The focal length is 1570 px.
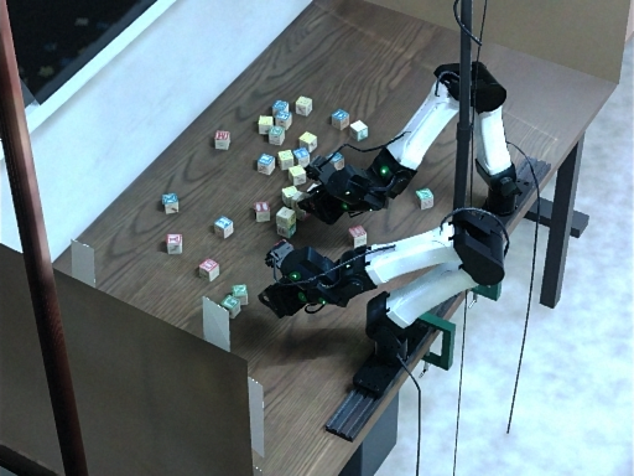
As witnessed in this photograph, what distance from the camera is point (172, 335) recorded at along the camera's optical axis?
2457 millimetres

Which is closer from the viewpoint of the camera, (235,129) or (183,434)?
(183,434)

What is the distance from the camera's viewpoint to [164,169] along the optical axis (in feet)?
11.817

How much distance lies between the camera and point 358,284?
115.87 inches

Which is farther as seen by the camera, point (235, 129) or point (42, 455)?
point (235, 129)

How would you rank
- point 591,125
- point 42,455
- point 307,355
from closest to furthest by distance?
point 42,455, point 307,355, point 591,125

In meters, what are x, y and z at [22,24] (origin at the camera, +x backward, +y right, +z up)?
(-3.040, -0.569, 0.413)

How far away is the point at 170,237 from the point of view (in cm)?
340.0

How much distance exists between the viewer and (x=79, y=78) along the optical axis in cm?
325.8

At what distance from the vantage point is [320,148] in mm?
3651

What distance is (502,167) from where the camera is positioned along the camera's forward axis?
10.889 ft

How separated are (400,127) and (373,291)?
1.771 feet

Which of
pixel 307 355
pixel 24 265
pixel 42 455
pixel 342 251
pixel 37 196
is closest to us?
pixel 37 196

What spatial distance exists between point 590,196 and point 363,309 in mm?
1525

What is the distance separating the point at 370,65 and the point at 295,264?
104.6cm

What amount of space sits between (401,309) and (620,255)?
62.49 inches

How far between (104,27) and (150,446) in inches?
39.49

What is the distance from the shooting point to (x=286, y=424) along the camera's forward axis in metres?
3.070

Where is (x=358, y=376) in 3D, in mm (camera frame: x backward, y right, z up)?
(-3105, 82, -273)

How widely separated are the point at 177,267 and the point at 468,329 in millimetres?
1133

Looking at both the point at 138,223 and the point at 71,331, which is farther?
the point at 138,223

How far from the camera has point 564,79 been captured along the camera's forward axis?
150.63 inches

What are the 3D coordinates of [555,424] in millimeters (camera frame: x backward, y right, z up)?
(-4008, 608, -475)
